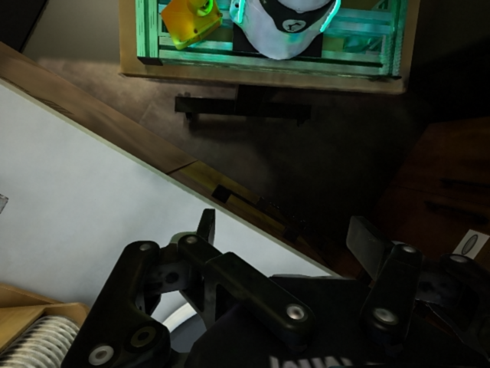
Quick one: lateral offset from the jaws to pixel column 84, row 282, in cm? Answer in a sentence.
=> Centering the tool tip on pixel column 84, row 282 calls for a sideways translation of 29.4 cm to the left.
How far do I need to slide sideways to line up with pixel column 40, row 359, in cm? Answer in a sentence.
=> The TCP must translate sideways to align with pixel column 40, row 359, by 29.4 cm to the left.
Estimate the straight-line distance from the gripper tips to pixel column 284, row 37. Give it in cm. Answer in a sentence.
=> The Euclidean distance from the gripper fingertips to pixel column 284, row 37 is 35.5 cm.
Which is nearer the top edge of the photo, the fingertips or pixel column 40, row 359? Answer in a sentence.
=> The fingertips are nearer the top of the photo than pixel column 40, row 359.
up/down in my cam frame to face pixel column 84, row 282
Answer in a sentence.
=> Per the wrist feed, pointing the jaws at pixel column 84, row 282 needs a move down.
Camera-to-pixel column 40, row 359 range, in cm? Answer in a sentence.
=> The distance from the camera to pixel column 40, row 359 comes out to 33.6 cm.
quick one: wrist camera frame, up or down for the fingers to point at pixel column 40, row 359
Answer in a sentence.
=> Judging by the wrist camera, the tool tip reaches alignment with pixel column 40, row 359 by moving down.
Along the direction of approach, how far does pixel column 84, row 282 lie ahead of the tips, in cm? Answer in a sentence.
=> Projected onto the approach axis, the distance from the fingertips to pixel column 84, row 282 comes to 21.4 cm.
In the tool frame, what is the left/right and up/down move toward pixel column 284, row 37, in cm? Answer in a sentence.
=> The sideways and vertical offset from the gripper's axis to pixel column 284, row 37 is 5.0 cm to the right and 18.1 cm up.
